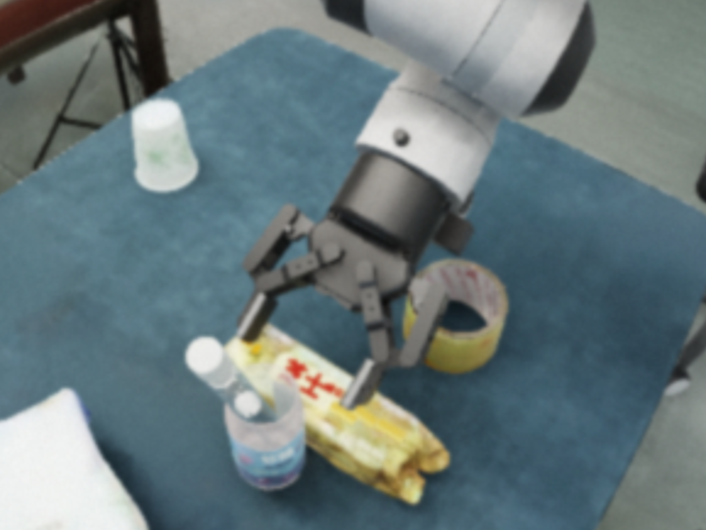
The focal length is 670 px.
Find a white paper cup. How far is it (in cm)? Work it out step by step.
Pixel: (160, 147)
Endpoints: (160, 100), (169, 190)
Size in the image = sqrt((169 - 160)^2 + (190 - 100)^2) = 90 px
Actual size: about 10.1 cm
Distance = focal length * actual size / size in the image = 670 * 10.1 / 90 = 75.2 cm
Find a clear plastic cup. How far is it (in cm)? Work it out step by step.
Pixel: (260, 445)
Endpoints: (227, 426), (304, 426)
Size in the image = 304 - 227 = 77 px
Actual size: about 5.3 cm
Distance = focal length * actual size / size in the image = 670 * 5.3 / 77 = 46.1 cm
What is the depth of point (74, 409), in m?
0.430
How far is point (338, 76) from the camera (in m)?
0.920
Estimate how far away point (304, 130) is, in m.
0.829
